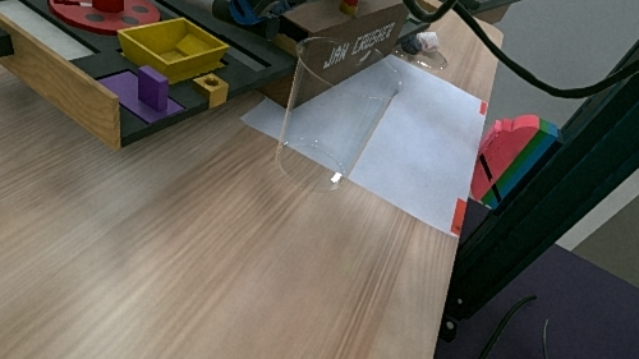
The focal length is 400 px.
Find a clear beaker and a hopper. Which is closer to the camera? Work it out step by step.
Clear beaker: pixel (340, 107), depth ≈ 25.4 cm
Hopper: pixel (173, 37), depth ≈ 30.5 cm
Depths: 25.4 < 30.5
Closer to the camera: clear beaker
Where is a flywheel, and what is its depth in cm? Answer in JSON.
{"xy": [113, 8], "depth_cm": 30.2}
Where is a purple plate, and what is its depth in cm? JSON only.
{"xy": [139, 101], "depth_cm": 24.7}
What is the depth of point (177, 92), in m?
0.265
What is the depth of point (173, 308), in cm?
21.4
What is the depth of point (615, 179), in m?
0.378
